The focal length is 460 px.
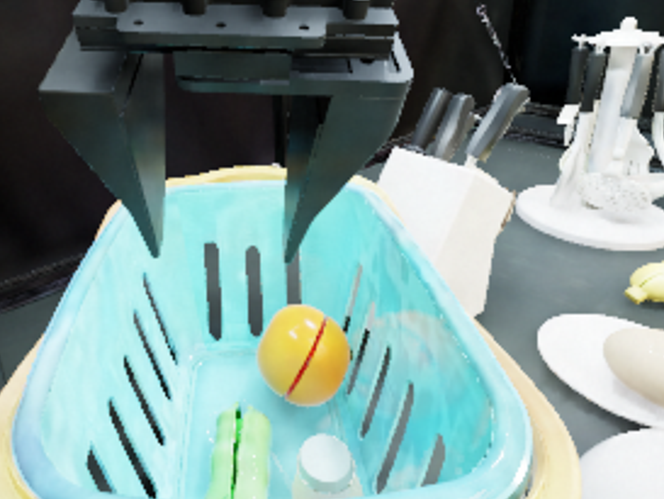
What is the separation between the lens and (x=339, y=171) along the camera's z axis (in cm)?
13.8

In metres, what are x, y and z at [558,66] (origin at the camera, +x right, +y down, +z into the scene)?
(0.398, -0.372, 0.931)

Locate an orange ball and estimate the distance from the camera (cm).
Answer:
(290, 324), 30.8 cm

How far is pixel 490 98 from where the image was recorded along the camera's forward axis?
0.96m

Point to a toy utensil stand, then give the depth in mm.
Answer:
(640, 227), 552 mm

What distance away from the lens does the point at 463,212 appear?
352 millimetres

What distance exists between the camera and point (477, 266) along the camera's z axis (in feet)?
1.30

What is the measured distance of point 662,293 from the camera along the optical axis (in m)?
0.45

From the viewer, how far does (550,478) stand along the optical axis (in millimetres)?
168

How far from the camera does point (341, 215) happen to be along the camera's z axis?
0.34 metres

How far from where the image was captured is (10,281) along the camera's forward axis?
0.39 m

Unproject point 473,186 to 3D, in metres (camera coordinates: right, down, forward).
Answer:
(0.087, -0.055, 0.347)
